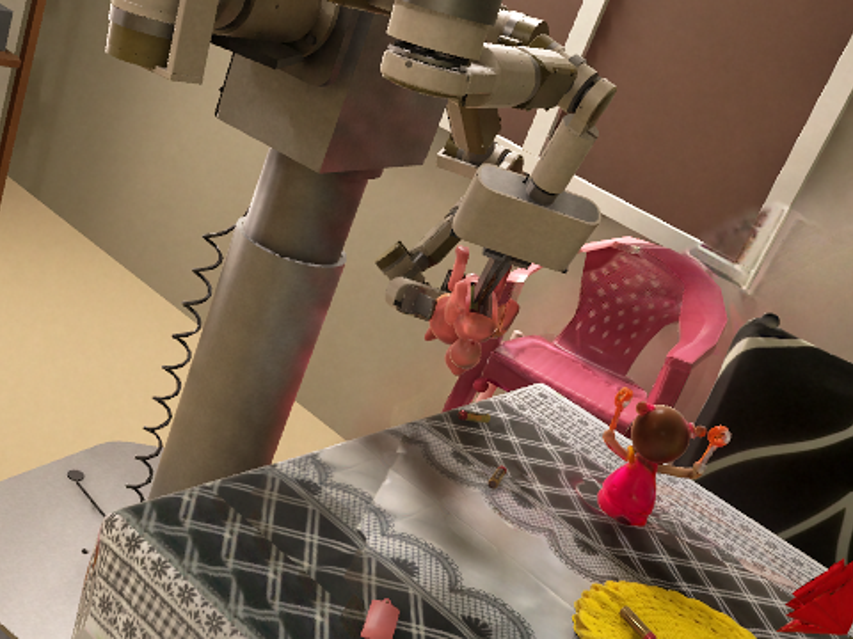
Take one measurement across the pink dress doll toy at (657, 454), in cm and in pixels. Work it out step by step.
Actual size ≈ 17.0 cm
Edges: (629, 525), (675, 410)
Size in the image = sqrt((675 - 629)^2 + (525 - 410)^2) = 124 px
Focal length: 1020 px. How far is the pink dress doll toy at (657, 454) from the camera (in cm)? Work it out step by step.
Distance = focal length * actual size / size in the image = 1020 * 17.0 / 124 = 139.8 cm
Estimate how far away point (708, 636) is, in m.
1.181
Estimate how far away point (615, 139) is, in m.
2.301
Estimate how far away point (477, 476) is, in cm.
134.6
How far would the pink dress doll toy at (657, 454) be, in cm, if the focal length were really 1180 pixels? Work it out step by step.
Distance = focal length * actual size / size in the image = 1180 * 17.0 / 124 = 161.8 cm
